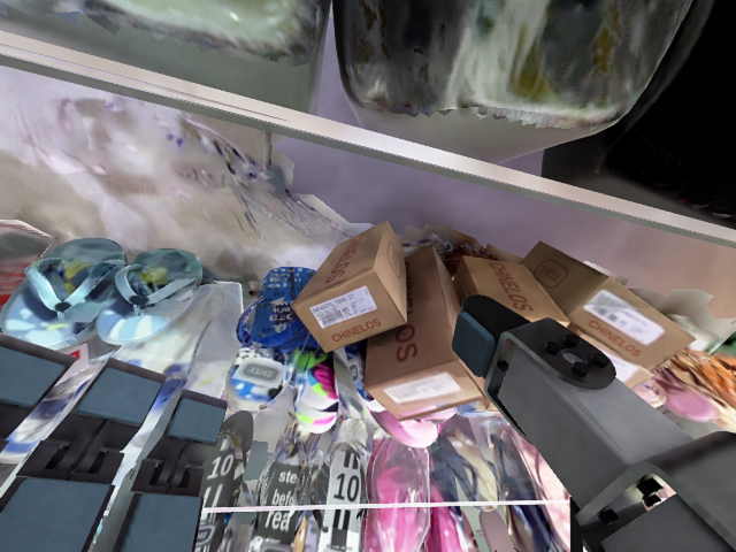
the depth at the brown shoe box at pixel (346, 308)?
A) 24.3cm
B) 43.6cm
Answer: A)
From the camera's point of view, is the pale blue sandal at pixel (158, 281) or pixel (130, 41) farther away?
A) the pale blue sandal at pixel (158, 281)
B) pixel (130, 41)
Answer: A)
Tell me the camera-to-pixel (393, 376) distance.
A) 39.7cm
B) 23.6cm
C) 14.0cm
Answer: B)
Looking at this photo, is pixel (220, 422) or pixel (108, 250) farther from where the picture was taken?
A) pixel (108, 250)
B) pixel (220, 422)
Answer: A)
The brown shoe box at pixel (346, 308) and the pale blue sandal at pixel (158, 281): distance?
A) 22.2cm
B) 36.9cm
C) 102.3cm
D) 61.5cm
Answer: A)
